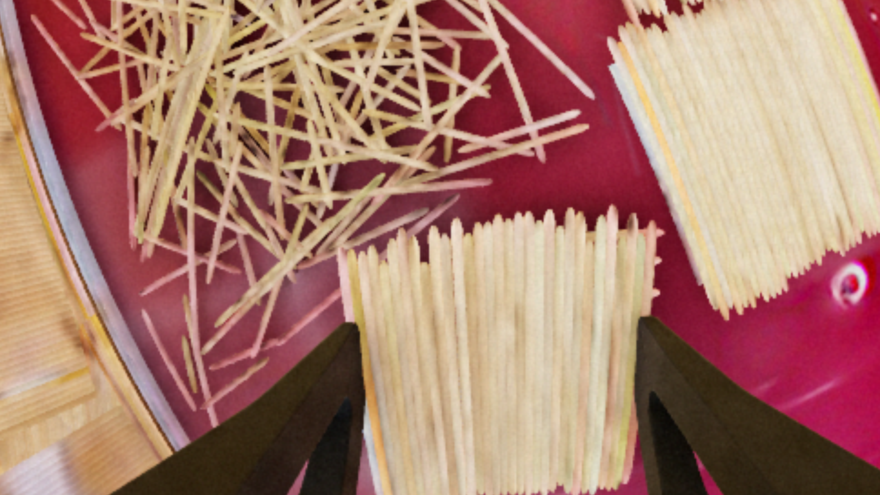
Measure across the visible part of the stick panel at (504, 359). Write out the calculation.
Physical size: about 5.5 cm
Edge pixels: (363, 381), (636, 339)
Size in pixels = sqrt((636 - 363)^2 + (381 - 339)^2) = 276 px
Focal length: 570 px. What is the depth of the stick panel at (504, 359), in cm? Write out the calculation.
Depth = focal length * physical size / size in pixels = 570 * 5.5 / 276 = 11.4 cm
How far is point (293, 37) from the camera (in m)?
0.114
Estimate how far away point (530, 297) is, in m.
0.107
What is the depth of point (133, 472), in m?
0.116
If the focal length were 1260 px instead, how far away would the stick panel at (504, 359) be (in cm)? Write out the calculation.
Depth = focal length * physical size / size in pixels = 1260 * 5.5 / 276 = 25.1 cm
